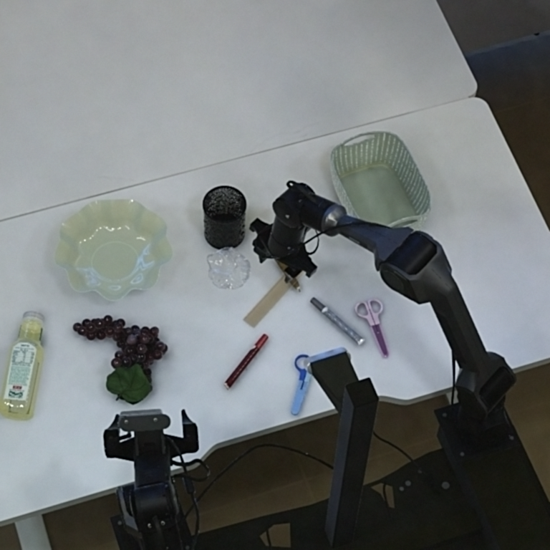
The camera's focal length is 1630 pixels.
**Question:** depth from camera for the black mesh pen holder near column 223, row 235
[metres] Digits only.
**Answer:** 3.09

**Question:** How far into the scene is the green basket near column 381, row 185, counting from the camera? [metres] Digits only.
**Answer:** 3.21

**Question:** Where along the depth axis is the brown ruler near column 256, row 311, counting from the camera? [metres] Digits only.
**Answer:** 3.06

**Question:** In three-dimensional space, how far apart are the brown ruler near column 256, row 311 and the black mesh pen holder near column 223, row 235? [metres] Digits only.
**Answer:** 0.16

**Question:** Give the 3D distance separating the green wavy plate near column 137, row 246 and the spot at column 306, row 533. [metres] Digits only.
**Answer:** 0.65

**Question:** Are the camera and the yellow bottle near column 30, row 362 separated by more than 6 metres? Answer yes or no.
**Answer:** no

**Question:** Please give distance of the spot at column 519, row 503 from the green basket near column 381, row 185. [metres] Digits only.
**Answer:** 0.71

